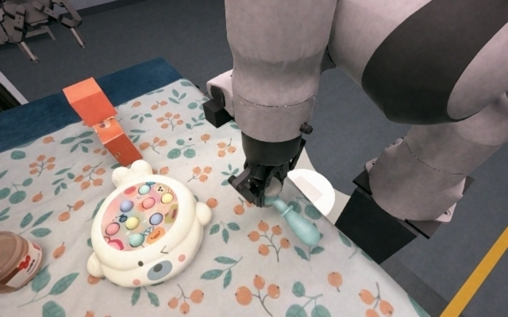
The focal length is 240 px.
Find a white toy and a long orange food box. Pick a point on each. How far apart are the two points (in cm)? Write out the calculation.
White toy: pixel (160, 229), depth: about 42.1 cm
Long orange food box: pixel (111, 135), depth: about 52.0 cm
Gap in the image plane: about 22.8 cm
Depth gap = 52.0 - 42.1 = 9.9 cm
Straight-line distance = sqrt(gap in the image plane^2 + depth gap^2) = sqrt(22.8^2 + 9.9^2) = 24.9 cm
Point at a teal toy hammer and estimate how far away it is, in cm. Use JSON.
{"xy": [310, 231], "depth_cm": 36.2}
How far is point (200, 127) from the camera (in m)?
0.65
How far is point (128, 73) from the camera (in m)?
0.84
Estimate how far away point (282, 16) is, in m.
0.16
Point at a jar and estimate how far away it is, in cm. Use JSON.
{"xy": [9, 281], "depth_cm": 38.4}
